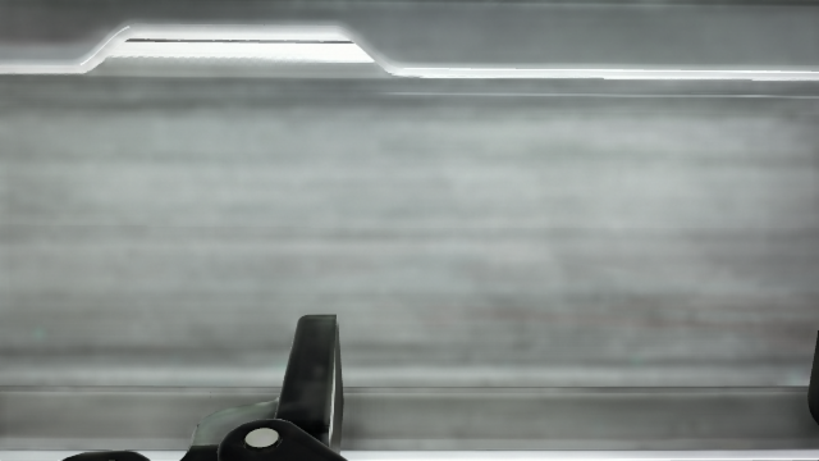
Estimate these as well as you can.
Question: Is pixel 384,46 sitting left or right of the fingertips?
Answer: left

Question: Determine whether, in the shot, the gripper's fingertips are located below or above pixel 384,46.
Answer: below

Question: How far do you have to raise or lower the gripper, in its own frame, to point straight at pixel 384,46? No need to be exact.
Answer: up by 5 cm

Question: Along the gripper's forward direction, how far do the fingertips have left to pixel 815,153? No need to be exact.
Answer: 12 cm

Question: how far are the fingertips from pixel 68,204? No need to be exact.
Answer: 18 cm

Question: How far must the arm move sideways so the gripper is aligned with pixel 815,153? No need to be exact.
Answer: right by 11 cm

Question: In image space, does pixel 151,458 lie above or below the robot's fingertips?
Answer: below

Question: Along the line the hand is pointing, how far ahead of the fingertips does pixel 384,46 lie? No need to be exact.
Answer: 2 cm

